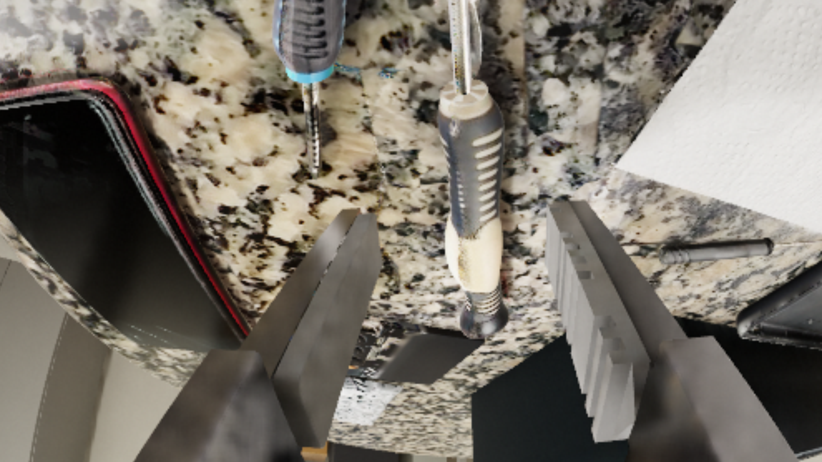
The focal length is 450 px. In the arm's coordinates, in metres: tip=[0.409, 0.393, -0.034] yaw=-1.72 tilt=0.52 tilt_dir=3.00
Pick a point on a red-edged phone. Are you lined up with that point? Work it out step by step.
Red-edged phone: at (120, 255)
Going straight down, the gripper lands at: (463, 178)
Offset right in the image ≈ -0.115 m
Offset up in the image ≈ -0.028 m
Image right, in the arm's axes = (cos(yaw), sin(yaw)) = (cos(-1.72), sin(-1.72)) = (-0.149, -0.989)
Image up, in the arm's axes = (-sin(yaw), cos(yaw)) = (0.989, -0.149)
Move = offset right × image right + offset up × image up = -0.115 × (-0.149, -0.989) + (-0.028) × (0.989, -0.149) = (-0.011, 0.118) m
Goal = tip + move = (0.409, 0.393) + (-0.011, 0.118) = (0.398, 0.511) m
Length of the move = √((-0.011)² + 0.118²) = 0.119 m
Lined up (within 0.02 m)? 0.119 ≥ 0.02, so no
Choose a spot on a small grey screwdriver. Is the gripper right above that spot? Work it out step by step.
Small grey screwdriver: at (680, 258)
Going straight down, the gripper lands at: (463, 178)
Offset right in the image ≈ 0.067 m
Offset up in the image ≈ -0.046 m
Image right, in the arm's axes = (cos(yaw), sin(yaw)) = (cos(-1.72), sin(-1.72)) = (-0.149, -0.989)
Image up, in the arm's axes = (-sin(yaw), cos(yaw)) = (0.989, -0.149)
Move = offset right × image right + offset up × image up = 0.067 × (-0.149, -0.989) + (-0.046) × (0.989, -0.149) = (-0.055, -0.059) m
Goal = tip + move = (0.409, 0.393) + (-0.055, -0.059) = (0.354, 0.334) m
Length of the move = √((-0.055)² + (-0.059)²) = 0.081 m
Lined up (within 0.02 m)? 0.081 ≥ 0.02, so no
